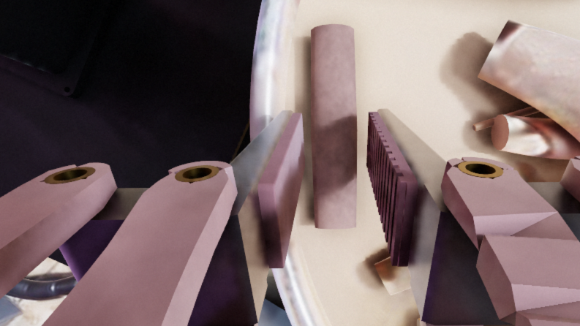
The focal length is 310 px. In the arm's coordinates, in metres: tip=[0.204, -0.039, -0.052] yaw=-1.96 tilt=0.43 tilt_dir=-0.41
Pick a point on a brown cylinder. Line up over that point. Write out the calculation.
Brown cylinder: at (325, 96)
Spot straight below the gripper: (335, 143)
Gap right in the picture ≈ -0.004 m
Gap up in the picture ≈ 0.017 m
Picture right, in the arm's axes = (cos(yaw), sin(yaw)) = (cos(-1.96), sin(-1.96)) = (-0.379, -0.925)
Picture up, in the arm's axes = (-sin(yaw), cos(yaw)) = (0.925, -0.379)
Move = gap right * picture right + gap up * picture up = -0.004 * (-0.379, -0.925) + 0.017 * (0.925, -0.379) = (0.017, -0.003) m
New position = tip + move = (0.204, -0.039) + (0.017, -0.003) = (0.221, -0.042) m
Distance to move = sqrt(0.017^2 + (-0.003)^2) = 0.017 m
Already lined up (within 0.02 m)? 0.017 < 0.02, so yes
